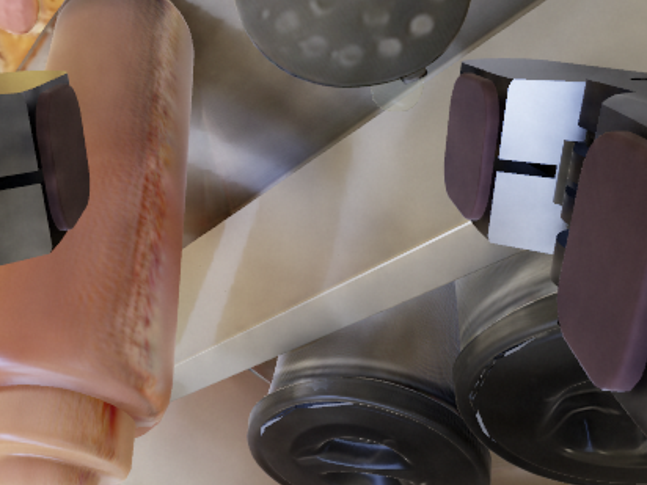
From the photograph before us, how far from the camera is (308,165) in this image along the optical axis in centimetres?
34.6

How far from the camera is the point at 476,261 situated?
22.1 centimetres

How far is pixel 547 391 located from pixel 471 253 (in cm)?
5.4

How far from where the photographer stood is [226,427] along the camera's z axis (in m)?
0.40

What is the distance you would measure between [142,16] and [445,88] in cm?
14.9

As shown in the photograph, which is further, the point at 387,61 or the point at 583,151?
the point at 387,61

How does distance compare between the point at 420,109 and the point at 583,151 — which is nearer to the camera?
the point at 583,151

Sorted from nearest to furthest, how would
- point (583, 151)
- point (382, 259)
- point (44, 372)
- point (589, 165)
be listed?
point (589, 165), point (583, 151), point (44, 372), point (382, 259)

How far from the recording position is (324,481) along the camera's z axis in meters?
0.29

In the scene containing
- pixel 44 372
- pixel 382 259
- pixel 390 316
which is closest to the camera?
pixel 44 372

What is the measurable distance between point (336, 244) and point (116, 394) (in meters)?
0.12

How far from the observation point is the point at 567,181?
0.11m

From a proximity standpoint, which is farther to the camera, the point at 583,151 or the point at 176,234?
the point at 176,234

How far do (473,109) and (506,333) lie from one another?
0.10m

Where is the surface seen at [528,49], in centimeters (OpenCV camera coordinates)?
(8.6, -8.2, 25.7)

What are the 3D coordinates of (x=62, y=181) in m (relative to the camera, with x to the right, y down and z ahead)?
(-0.055, -0.013, 0.115)

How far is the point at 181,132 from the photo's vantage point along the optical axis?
0.26m

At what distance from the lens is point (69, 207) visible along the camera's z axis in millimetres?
120

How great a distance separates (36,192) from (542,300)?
15.4 centimetres

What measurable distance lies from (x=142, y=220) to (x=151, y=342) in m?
0.05

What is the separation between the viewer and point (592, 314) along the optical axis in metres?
0.08

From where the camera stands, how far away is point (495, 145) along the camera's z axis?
0.389 feet

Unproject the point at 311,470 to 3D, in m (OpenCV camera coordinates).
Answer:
(-0.006, 0.112, 0.281)
